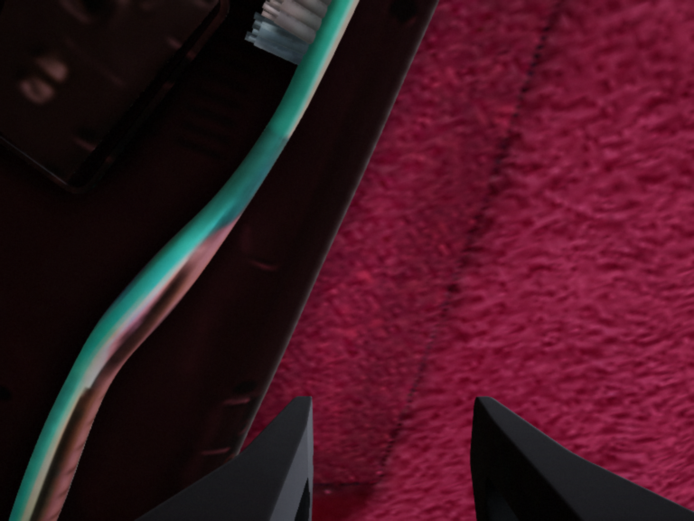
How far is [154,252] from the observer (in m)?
0.19

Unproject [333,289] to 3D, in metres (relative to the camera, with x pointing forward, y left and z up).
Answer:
(0.220, 0.004, -0.008)

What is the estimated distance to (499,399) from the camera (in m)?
0.24

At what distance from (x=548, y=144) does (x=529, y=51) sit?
0.02 meters

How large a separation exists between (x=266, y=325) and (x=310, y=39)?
7.5 cm

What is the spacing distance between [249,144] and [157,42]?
2.9 cm

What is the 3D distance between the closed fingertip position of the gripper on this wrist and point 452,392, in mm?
94

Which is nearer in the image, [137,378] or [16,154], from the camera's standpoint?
[16,154]

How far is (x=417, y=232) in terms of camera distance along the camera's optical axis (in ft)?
0.70

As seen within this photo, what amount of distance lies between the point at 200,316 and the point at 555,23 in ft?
0.35

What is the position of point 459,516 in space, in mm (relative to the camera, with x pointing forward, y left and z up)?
(254, -35, -80)

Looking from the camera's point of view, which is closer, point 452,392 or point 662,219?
point 662,219

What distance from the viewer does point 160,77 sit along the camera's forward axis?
0.542 feet

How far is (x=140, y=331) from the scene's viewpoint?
175 millimetres

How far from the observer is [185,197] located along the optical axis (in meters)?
0.18

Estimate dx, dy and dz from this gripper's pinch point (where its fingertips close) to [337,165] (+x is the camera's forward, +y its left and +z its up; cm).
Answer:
(3.6, 1.0, 5.0)

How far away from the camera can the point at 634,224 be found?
0.690ft

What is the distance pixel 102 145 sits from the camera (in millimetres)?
173

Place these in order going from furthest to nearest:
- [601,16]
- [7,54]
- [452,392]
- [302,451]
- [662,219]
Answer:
[452,392]
[662,219]
[601,16]
[7,54]
[302,451]

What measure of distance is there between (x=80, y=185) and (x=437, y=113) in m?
0.09

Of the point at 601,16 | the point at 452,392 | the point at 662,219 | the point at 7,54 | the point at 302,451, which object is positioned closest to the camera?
the point at 302,451

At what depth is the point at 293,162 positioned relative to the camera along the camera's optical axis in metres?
0.18

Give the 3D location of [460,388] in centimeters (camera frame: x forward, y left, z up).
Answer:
(23.3, -3.2, -3.7)

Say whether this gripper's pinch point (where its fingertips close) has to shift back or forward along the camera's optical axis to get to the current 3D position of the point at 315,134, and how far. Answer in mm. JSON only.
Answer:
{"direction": "forward", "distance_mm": 30}

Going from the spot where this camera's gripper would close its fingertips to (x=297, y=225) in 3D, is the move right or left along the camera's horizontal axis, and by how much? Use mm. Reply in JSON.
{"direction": "left", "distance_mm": 19}

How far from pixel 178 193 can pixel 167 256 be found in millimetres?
16
